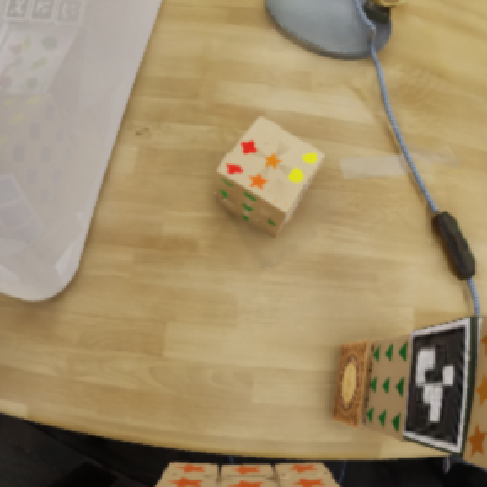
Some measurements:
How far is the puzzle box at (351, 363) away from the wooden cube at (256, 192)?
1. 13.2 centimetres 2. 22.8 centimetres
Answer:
1.
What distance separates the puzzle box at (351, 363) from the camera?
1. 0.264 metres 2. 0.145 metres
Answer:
1.
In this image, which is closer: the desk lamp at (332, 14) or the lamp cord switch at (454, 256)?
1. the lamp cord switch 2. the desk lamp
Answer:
1.
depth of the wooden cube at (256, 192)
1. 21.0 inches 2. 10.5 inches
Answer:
2.
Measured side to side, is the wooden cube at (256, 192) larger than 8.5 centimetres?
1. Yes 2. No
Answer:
2.
